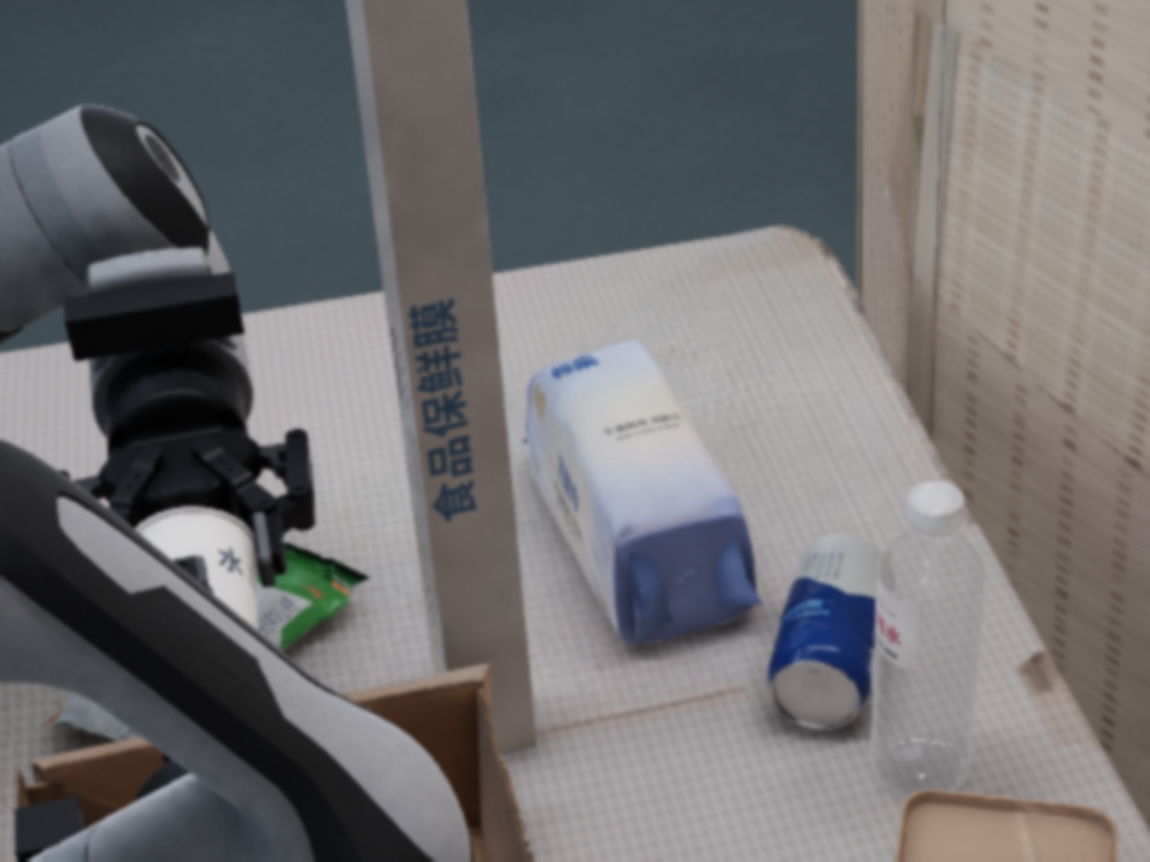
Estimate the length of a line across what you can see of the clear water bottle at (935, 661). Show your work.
Physical size ≈ 5.8 cm
Edge pixels: (875, 657), (978, 664)
Size in the image = √((978 − 875)² + (664 − 657)²) = 103 px
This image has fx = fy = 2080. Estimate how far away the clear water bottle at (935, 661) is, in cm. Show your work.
Distance from the camera = focal length × physical size / size in the image = 2080 × 5.8 / 103 = 117.1 cm
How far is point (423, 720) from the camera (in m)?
1.165
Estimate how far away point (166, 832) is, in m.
0.711
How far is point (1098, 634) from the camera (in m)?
1.759
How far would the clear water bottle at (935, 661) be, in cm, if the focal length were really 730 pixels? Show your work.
Distance from the camera = focal length × physical size / size in the image = 730 × 5.8 / 103 = 41.1 cm
